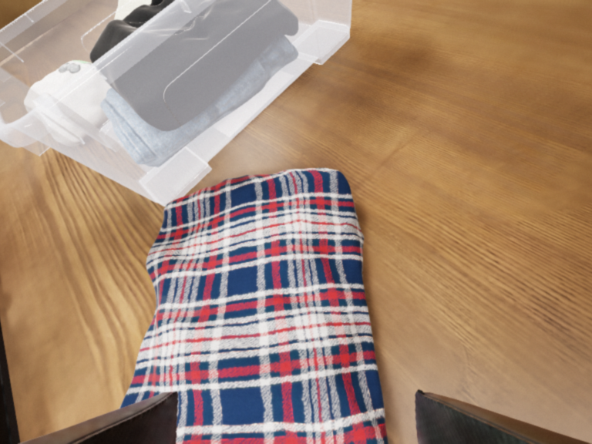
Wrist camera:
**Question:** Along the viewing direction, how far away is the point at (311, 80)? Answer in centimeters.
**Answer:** 31 cm.

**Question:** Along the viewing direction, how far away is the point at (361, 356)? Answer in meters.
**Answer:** 0.15 m.

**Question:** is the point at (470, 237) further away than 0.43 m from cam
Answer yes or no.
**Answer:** No.

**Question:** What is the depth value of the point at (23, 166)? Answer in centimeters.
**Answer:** 40 cm.

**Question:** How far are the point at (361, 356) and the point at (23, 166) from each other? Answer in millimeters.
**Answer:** 597 mm.

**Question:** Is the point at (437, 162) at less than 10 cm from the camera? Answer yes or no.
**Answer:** No.

